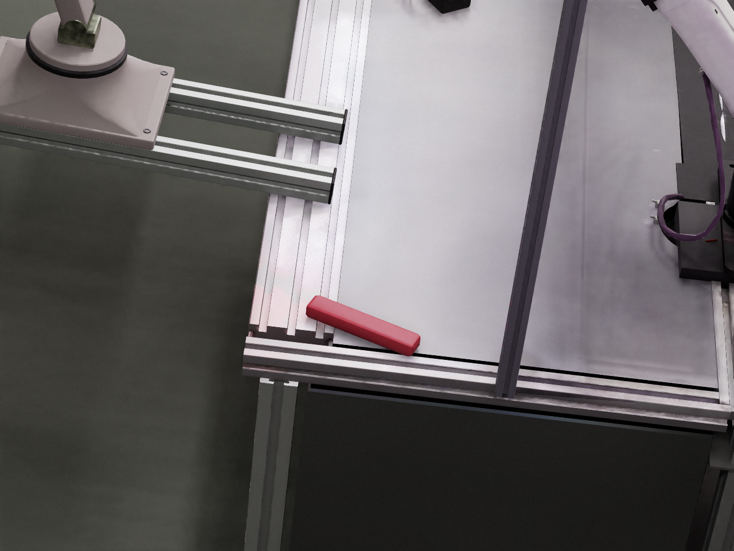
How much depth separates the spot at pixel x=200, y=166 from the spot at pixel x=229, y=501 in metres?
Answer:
around 1.0 m
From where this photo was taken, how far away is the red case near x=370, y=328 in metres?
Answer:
around 2.6 m
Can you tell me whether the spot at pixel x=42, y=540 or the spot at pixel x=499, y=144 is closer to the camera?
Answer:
the spot at pixel x=499, y=144
